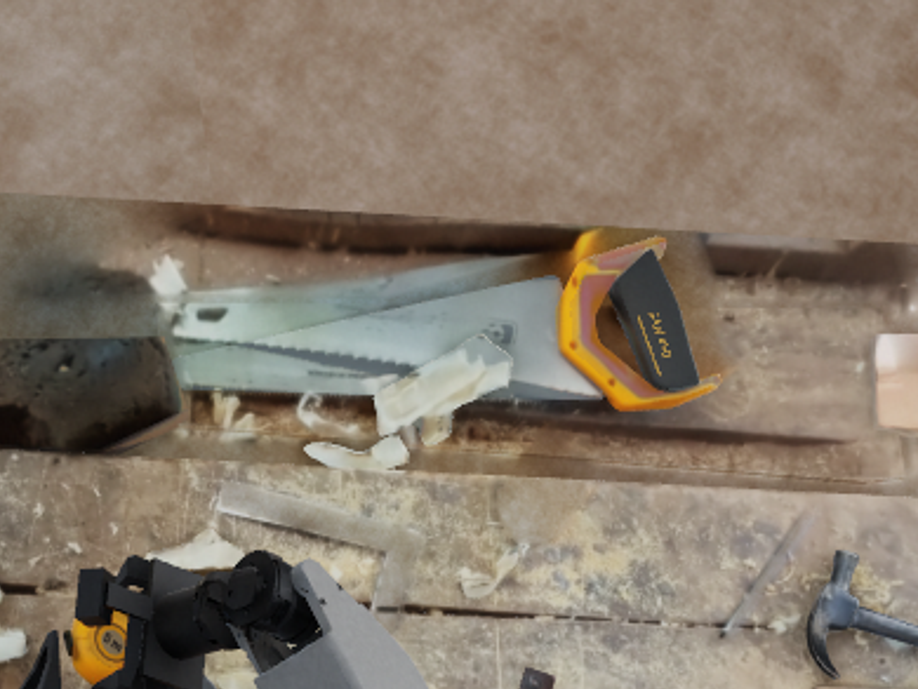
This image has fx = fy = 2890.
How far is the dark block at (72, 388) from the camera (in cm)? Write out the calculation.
True span ≈ 10.9 cm
Endpoints: (72, 338), (74, 453)
Span in the image = √((74 − 72)² + (453 − 338)²) = 115 px
Depth = focal length × true span ÷ span in the image = 2890 × 10.9 ÷ 115 = 273.9 cm
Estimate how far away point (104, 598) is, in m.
2.337
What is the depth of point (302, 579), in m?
2.283
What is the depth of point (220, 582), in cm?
231.3
